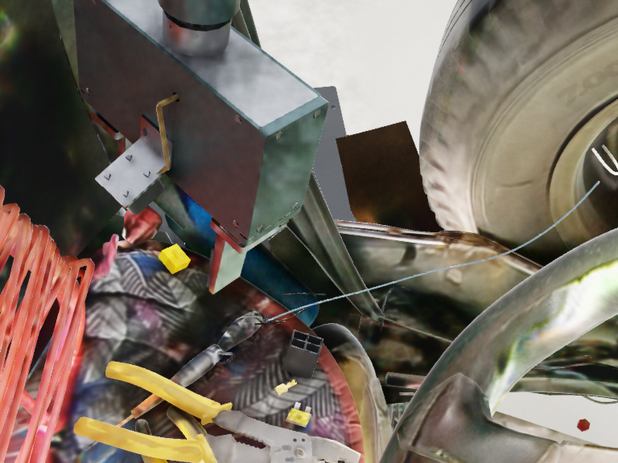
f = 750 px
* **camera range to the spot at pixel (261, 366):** 0.67m
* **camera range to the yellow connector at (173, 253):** 0.71m
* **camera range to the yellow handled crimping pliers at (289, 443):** 0.61m
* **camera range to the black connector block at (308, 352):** 0.65m
